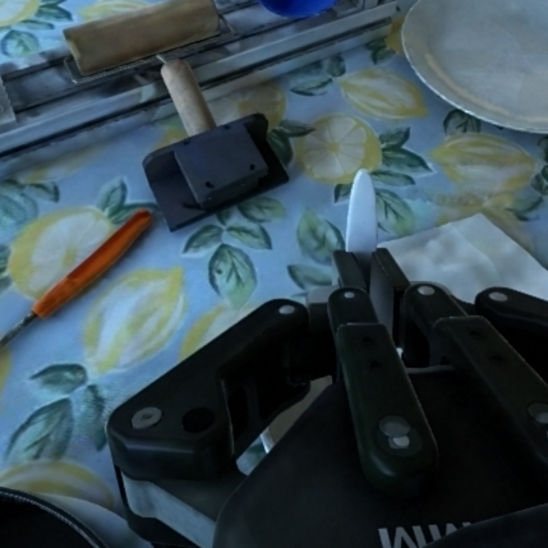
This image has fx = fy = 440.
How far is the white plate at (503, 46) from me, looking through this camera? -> roughly 426 mm
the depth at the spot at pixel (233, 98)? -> roughly 404 mm
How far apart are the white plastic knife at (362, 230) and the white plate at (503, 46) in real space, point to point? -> roughly 402 mm
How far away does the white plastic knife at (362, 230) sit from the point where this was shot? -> roughly 157 mm
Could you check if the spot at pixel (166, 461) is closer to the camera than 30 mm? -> no
